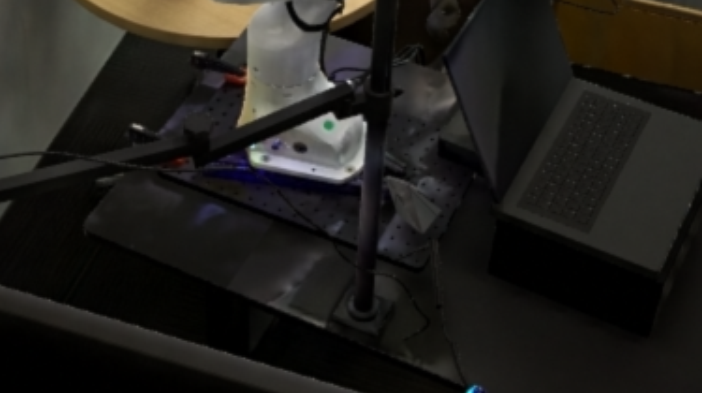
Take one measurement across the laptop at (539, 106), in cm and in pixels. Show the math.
Actual span ≈ 42.6 cm
Edges: (461, 28), (673, 240)
Apparent span = √((673 - 461)² + (240 - 28)²) = 300 px
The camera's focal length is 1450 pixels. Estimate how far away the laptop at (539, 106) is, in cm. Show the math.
Distance from the camera = focal length × actual span / apparent span = 1450 × 42.6 / 300 = 205.9 cm
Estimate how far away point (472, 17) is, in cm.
202.3
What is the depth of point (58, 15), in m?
3.22
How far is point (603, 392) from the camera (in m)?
2.01
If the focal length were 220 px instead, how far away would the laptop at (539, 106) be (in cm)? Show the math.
Distance from the camera = focal length × actual span / apparent span = 220 × 42.6 / 300 = 31.2 cm
